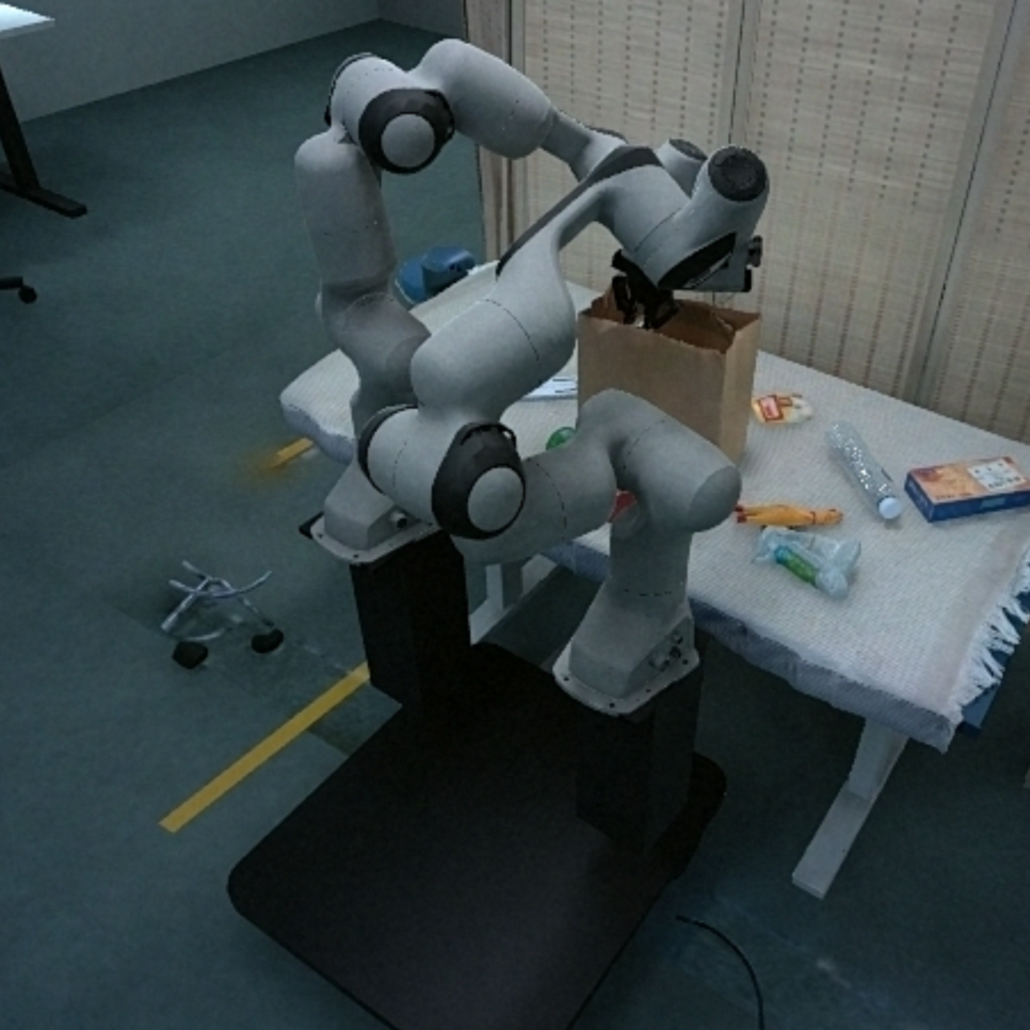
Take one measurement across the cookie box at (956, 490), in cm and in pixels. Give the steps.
Physical span ≈ 21.3 cm
Endpoints: (909, 497), (1029, 480)
Span in the image = sqrt((1029 - 909)^2 + (497 - 480)^2) = 121 px
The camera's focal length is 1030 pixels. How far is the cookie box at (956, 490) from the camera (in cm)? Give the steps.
Depth = focal length * physical span / span in the image = 1030 * 21.3 / 121 = 181.3 cm
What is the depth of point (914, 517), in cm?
177.7
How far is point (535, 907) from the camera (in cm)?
179.5
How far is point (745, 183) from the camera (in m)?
1.157
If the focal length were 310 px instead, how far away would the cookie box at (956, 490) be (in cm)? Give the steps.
Depth = focal length * physical span / span in the image = 310 * 21.3 / 121 = 54.6 cm
